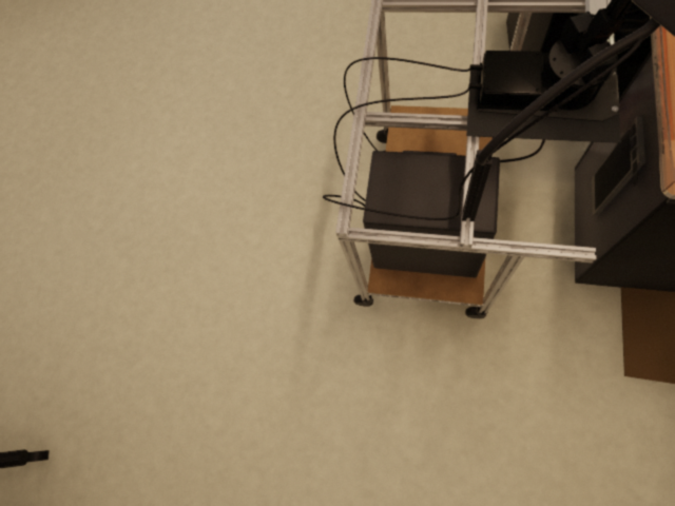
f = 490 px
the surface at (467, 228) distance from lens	82.7 cm
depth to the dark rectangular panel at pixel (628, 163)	99.9 cm
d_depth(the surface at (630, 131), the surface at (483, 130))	14.4 cm
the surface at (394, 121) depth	93.1 cm
